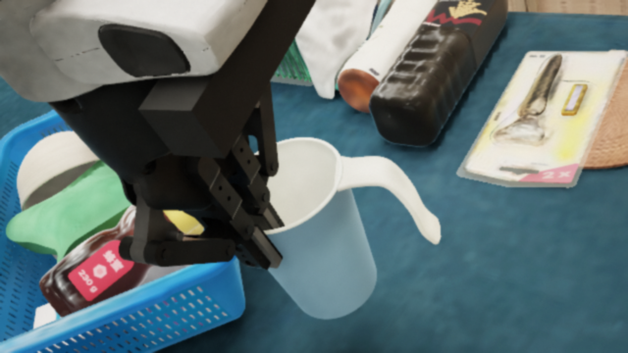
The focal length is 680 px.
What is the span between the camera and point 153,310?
54.4 cm

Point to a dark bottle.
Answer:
(440,60)

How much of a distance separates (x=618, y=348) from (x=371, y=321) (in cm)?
18.4

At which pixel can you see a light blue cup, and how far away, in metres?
(312,202), 0.471 metres

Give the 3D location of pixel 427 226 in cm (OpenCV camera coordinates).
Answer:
(7.1, 3.1, 42.3)

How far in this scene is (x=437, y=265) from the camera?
22.46 inches

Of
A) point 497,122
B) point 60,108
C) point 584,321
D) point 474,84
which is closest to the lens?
point 60,108

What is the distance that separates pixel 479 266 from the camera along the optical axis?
0.56 metres

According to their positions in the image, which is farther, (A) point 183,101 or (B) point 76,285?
(B) point 76,285

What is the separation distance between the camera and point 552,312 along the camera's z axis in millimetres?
503

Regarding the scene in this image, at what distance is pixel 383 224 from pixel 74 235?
11.02 inches

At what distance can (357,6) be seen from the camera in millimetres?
799

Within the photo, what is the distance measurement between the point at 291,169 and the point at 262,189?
79mm

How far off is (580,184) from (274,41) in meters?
0.40

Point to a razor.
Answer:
[575,104]

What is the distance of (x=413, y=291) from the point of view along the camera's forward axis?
55.9 centimetres

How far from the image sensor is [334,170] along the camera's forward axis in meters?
0.44

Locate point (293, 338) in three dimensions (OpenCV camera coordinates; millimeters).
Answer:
(-17, 136, 565)

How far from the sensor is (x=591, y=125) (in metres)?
0.62

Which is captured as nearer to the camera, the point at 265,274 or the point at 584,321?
the point at 584,321
